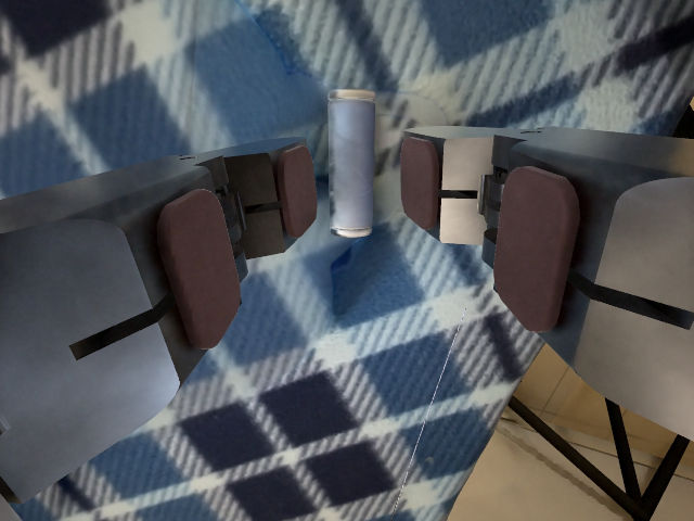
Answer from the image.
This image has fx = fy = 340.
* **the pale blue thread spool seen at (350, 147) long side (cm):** 6
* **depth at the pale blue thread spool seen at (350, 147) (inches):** 6
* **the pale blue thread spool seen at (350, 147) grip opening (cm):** 2
